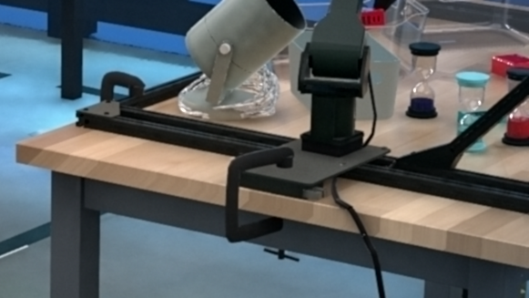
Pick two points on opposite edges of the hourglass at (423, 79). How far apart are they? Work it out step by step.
Actual size ≈ 10.9 cm
Opposite edges: (421, 119), (425, 42)
Size in the image = √((425 − 421)² + (119 − 42)²) = 77 px
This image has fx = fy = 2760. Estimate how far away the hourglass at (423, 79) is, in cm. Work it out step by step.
Depth = focal length × actual size / size in the image = 2760 × 10.9 / 77 = 390.7 cm
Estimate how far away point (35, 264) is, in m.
5.738
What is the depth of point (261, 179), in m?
3.533
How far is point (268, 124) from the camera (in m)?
3.862
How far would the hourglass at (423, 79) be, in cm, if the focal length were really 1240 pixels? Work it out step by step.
Depth = focal length × actual size / size in the image = 1240 × 10.9 / 77 = 175.5 cm
